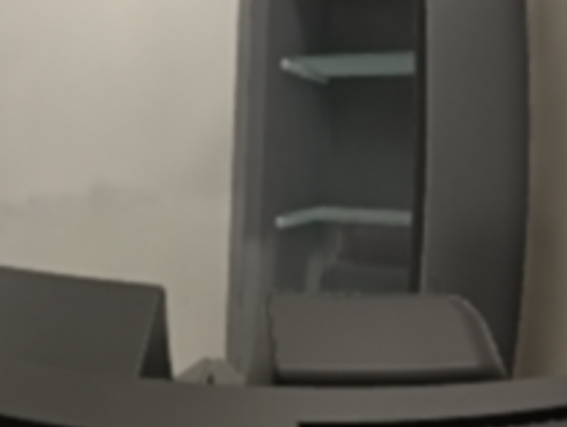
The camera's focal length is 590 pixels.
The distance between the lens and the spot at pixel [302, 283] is 92.4 cm.
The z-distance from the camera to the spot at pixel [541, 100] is 14.5 cm.
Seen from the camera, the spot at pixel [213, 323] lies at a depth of 139.4 cm.
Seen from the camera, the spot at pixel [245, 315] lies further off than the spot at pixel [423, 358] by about 74.5 cm.
